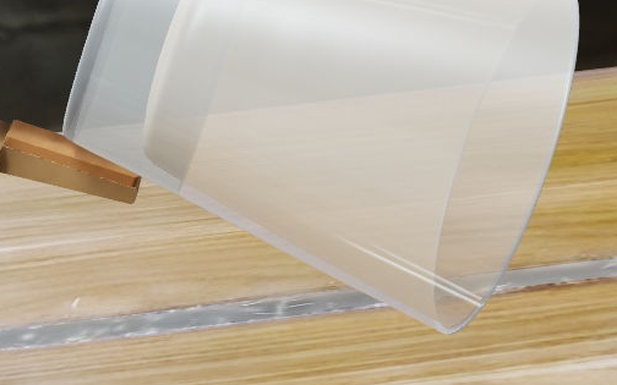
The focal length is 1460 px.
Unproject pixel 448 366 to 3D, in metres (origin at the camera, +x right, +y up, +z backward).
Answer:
(0.057, -0.071, -0.609)

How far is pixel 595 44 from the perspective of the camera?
0.911m

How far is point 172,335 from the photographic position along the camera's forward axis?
655 millimetres

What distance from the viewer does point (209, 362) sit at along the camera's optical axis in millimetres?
630

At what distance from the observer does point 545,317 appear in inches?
25.12

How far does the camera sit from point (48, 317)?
2.238 ft

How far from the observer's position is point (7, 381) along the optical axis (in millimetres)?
631

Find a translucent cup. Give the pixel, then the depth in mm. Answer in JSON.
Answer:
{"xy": [349, 113], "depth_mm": 325}

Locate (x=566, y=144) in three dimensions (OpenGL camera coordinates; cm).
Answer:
(14.1, 2.6, -80.9)

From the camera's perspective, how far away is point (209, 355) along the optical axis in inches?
25.02

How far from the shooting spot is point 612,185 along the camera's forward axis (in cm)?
75.5
